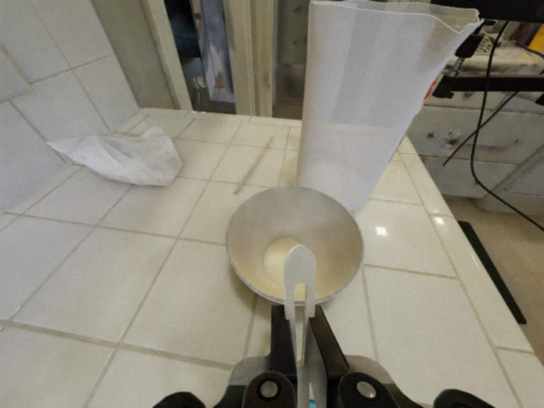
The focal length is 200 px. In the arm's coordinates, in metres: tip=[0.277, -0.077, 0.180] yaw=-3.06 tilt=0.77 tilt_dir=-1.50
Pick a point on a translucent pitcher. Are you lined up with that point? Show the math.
Translucent pitcher: at (377, 55)
Going straight down, the gripper lands at: (282, 355)
Gap right in the image ≈ 0.066 m
Gap up in the image ≈ 0.162 m
Image right, in the arm's axes = (cos(yaw), sin(yaw)) = (cos(-3.06), sin(-3.06)) = (-0.997, -0.082)
Image up, in the arm's axes = (-sin(yaw), cos(yaw)) = (0.082, -0.997)
Move = gap right × image right + gap up × image up = 0.066 × (-0.997, -0.082) + 0.162 × (0.082, -0.997) = (-0.053, -0.167) m
New position = tip + move = (0.277, -0.077) + (-0.053, -0.167) = (0.224, -0.244) m
Length of the move = √((-0.053)² + (-0.167)²) = 0.175 m
Lined up (within 0.02 m)? 0.175 ≥ 0.02, so no
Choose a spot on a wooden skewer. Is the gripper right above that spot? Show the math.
Wooden skewer: at (238, 188)
Going straight down, the gripper lands at: (282, 355)
Gap right in the image ≈ -0.062 m
Gap up in the image ≈ 0.205 m
Image right, in the arm's axes = (cos(yaw), sin(yaw)) = (cos(-3.06), sin(-3.06)) = (-0.997, -0.082)
Image up, in the arm's axes = (-sin(yaw), cos(yaw)) = (0.082, -0.997)
Move = gap right × image right + gap up × image up = -0.062 × (-0.997, -0.082) + 0.205 × (0.082, -0.997) = (0.079, -0.199) m
New position = tip + move = (0.277, -0.077) + (0.079, -0.199) = (0.356, -0.276) m
Length of the move = √(0.079² + (-0.199)²) = 0.214 m
Lined up (within 0.02 m)? 0.214 ≥ 0.02, so no
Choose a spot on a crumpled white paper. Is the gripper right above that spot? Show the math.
Crumpled white paper: at (129, 156)
Going straight down, the gripper lands at: (282, 355)
Gap right in the image ≈ -0.219 m
Gap up in the image ≈ 0.230 m
Image right, in the arm's axes = (cos(yaw), sin(yaw)) = (cos(-3.06), sin(-3.06)) = (-0.997, -0.082)
Image up, in the arm's axes = (-sin(yaw), cos(yaw)) = (0.082, -0.997)
Move = gap right × image right + gap up × image up = -0.219 × (-0.997, -0.082) + 0.230 × (0.082, -0.997) = (0.237, -0.211) m
New position = tip + move = (0.277, -0.077) + (0.237, -0.211) = (0.514, -0.288) m
Length of the move = √(0.237² + (-0.211)²) = 0.317 m
Lined up (within 0.02 m)? 0.317 ≥ 0.02, so no
